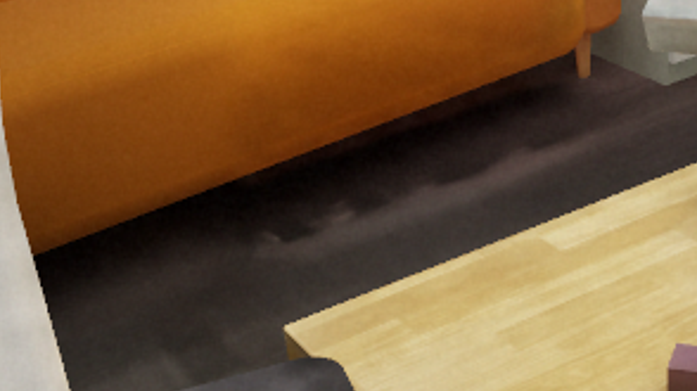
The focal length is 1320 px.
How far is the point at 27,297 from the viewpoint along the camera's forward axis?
0.33 meters

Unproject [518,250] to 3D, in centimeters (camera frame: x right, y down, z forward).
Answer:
(11.7, 3.8, 90.5)

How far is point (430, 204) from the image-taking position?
2.55 m

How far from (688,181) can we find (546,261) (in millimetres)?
149

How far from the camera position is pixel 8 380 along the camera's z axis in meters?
0.32

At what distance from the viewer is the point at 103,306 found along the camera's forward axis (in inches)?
93.15

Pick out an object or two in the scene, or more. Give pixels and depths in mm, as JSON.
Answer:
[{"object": "purple cube", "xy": [691, 385], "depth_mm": 718}]

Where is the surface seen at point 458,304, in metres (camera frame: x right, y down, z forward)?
(0.072, 0.071, 0.853)

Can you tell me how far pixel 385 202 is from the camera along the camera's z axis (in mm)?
2579

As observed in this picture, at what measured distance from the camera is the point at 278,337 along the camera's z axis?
220.2 cm

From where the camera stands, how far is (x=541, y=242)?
0.91 meters

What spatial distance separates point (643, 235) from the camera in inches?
35.43
